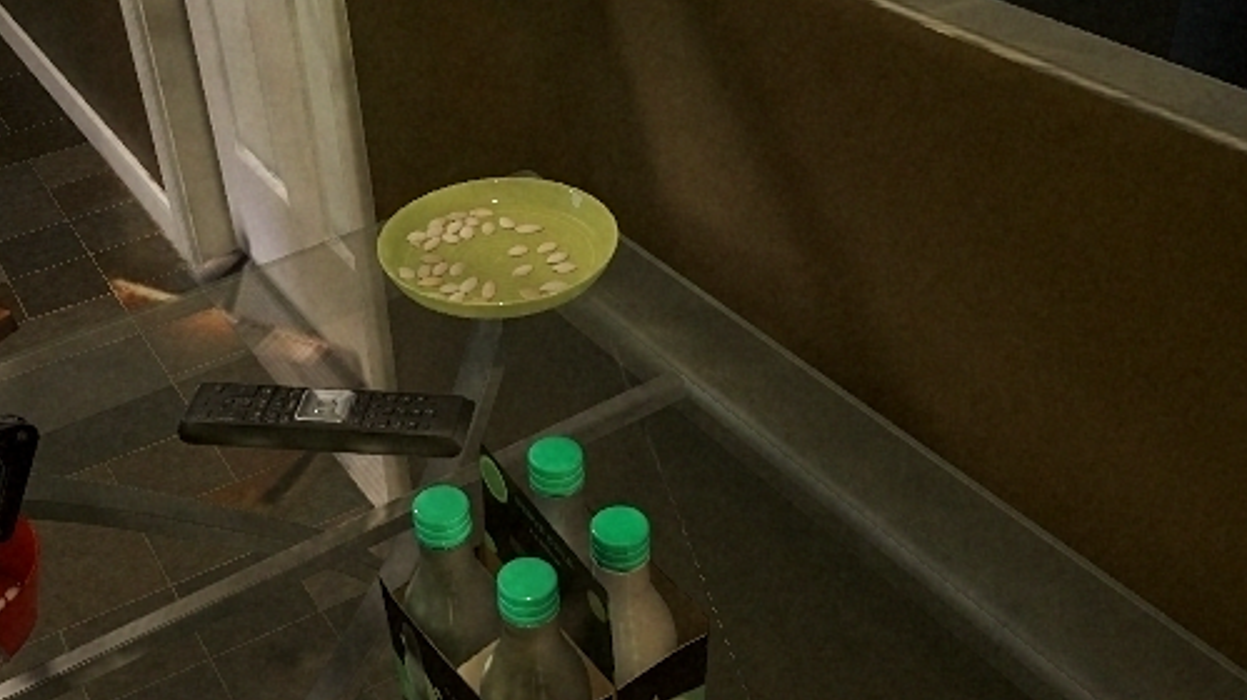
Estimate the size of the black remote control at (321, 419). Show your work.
Actual size ≈ 18.9 cm
Edge pixels: (185, 412), (469, 428)
Size in pixels = sqrt((469 - 185)^2 + (428 - 412)^2) = 284 px
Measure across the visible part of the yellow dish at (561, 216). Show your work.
Actual size ≈ 18.4 cm
Edge pixels: (377, 248), (614, 248)
Size in pixels = 614 - 377 = 237 px
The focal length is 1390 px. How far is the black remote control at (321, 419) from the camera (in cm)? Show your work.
Depth = focal length * actual size / size in pixels = 1390 * 18.9 / 284 = 92.5 cm
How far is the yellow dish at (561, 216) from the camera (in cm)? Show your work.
Depth = focal length * actual size / size in pixels = 1390 * 18.4 / 237 = 107.9 cm
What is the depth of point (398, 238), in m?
1.10
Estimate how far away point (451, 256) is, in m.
1.09
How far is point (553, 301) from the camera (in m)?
1.01
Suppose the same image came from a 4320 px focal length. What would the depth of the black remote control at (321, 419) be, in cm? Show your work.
Depth = focal length * actual size / size in pixels = 4320 * 18.9 / 284 = 287.5 cm
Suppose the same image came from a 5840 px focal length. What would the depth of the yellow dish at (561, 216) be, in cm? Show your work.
Depth = focal length * actual size / size in pixels = 5840 * 18.4 / 237 = 453.4 cm
